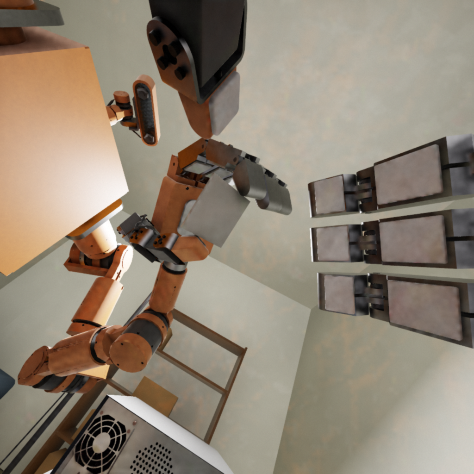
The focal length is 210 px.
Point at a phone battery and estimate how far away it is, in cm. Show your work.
Position in the image: (211, 226)
Endpoints: (200, 237), (231, 187)
Apparent span = √((231 - 200)² + (237 - 187)²) = 59 px
True span ≈ 6.3 cm
Depth = focal length · true span / apparent span = 210 · 6.3 / 59 = 22.4 cm
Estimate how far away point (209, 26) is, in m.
0.069
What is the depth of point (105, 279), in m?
0.615
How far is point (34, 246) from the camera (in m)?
0.396
